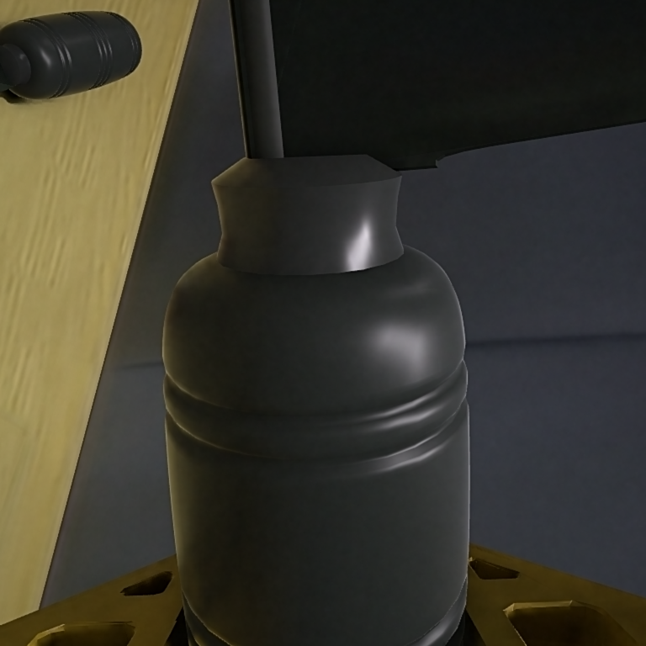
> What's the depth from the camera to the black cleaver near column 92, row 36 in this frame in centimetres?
approximately 31.3 cm
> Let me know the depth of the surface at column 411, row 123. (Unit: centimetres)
approximately 5.5 cm
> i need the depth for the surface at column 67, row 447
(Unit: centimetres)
approximately 32.7 cm
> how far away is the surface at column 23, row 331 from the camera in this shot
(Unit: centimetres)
approximately 30.6 cm
